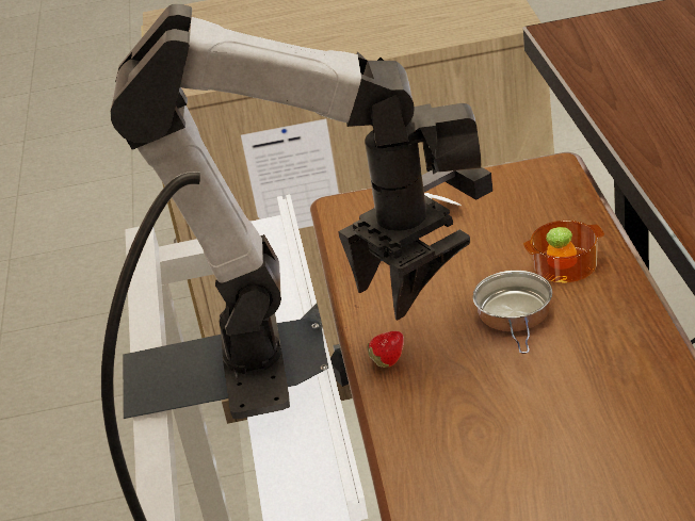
Query: The silver pan @ column 512, row 307 — depth?
Result: 164 cm.
Query: Pixel column 394, row 471 — depth?
Result: 143 cm.
Query: Pixel column 409, row 323 — depth?
Result: 164 cm.
Query: Pixel column 214, row 266 — depth?
Result: 149 cm.
